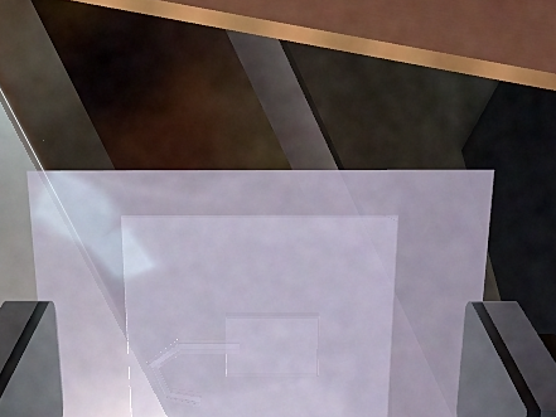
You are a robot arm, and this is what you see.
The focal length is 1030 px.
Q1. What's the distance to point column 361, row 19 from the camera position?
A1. about 21.1 cm

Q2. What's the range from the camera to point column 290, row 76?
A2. about 68.9 cm

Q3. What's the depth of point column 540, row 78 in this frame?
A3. about 19.5 cm

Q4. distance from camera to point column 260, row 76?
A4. about 69.1 cm

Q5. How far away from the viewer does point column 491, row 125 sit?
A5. about 108.7 cm

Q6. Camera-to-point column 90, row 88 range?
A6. about 117.9 cm

